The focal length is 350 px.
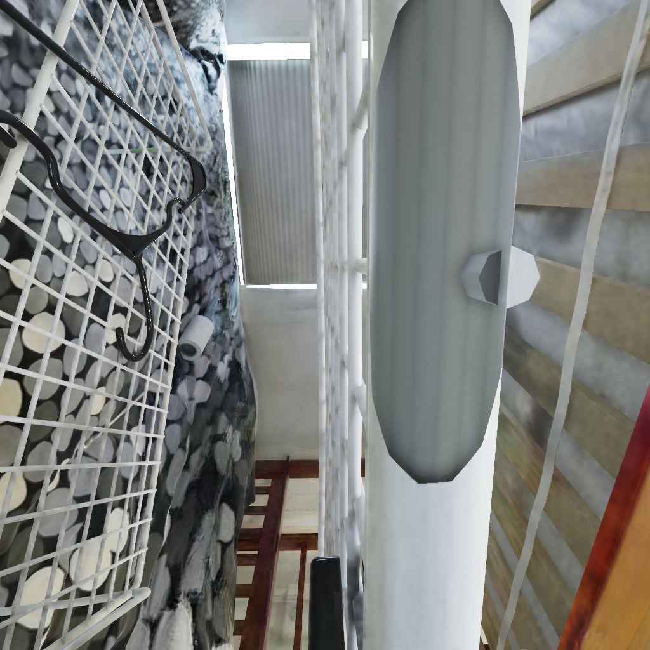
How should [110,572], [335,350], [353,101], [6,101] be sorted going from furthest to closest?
[110,572] > [6,101] > [335,350] > [353,101]

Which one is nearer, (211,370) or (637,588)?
(637,588)

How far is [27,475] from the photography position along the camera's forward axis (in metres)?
0.39

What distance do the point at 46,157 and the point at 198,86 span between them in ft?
2.87

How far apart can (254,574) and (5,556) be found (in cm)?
96.7

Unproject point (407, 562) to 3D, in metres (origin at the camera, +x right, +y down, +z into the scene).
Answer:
(0.004, 0.011, 0.017)

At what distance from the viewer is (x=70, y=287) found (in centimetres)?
43.1

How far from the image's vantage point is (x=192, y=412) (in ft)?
2.70

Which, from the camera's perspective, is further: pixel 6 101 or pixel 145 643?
pixel 145 643

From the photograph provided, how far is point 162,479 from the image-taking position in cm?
63.9

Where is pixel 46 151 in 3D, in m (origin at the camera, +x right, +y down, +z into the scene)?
(-0.171, -0.107, 0.217)

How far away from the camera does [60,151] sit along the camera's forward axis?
1.396 ft

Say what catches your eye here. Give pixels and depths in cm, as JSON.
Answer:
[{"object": "white wire rack", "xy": [82, 630], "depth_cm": 25.9}, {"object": "black coat hanger", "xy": [125, 244], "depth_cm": 30.8}, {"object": "white cylinder", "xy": [204, 328], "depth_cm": 86.4}]

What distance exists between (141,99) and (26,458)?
581mm

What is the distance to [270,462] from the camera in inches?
63.13

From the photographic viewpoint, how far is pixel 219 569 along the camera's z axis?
805mm

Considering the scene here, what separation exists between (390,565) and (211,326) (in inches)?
36.24

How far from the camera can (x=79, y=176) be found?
46.8 cm
